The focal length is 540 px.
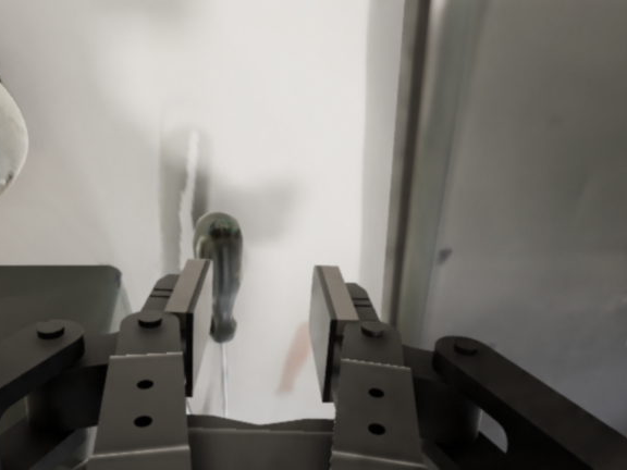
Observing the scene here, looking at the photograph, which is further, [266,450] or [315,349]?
[315,349]

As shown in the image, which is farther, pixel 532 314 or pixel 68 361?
pixel 532 314

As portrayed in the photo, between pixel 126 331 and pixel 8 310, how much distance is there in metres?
0.117

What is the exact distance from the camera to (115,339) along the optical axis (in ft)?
0.372

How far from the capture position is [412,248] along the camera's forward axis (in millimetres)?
186

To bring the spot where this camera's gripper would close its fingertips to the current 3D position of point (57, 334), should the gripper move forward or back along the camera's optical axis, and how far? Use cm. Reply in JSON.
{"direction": "back", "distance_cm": 5.1}

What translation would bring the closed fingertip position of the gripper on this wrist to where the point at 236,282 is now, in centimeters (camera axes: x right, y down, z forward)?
(-1.5, 0.0, 5.8)

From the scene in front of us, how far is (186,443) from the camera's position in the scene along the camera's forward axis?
2.80 inches

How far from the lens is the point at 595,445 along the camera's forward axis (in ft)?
0.285

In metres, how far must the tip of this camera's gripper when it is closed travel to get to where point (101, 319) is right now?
0.079

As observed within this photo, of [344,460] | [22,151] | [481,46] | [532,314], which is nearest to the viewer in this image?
[344,460]

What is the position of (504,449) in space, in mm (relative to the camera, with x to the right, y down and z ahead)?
(95, 107, 275)

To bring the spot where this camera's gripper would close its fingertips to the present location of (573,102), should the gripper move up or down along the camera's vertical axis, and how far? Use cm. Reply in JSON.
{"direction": "up", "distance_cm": 5.5}

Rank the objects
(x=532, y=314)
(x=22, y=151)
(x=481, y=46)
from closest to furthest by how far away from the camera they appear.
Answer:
1. (x=481, y=46)
2. (x=22, y=151)
3. (x=532, y=314)

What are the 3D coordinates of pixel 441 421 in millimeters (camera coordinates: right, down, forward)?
(26, 38, 112)

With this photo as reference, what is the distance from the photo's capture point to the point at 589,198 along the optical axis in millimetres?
172

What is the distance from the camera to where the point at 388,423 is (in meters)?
0.079

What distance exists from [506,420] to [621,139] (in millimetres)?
102

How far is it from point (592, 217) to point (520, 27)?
0.237 feet

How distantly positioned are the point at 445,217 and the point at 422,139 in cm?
2.9

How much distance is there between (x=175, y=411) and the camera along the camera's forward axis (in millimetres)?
77

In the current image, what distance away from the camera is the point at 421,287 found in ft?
0.640

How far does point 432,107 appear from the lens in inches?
5.92

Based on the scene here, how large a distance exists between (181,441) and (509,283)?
0.152 meters

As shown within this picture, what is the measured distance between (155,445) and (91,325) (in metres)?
0.137

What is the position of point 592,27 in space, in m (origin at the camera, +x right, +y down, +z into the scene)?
(0.068, -0.051, 0.137)

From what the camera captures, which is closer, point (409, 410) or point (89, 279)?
point (409, 410)
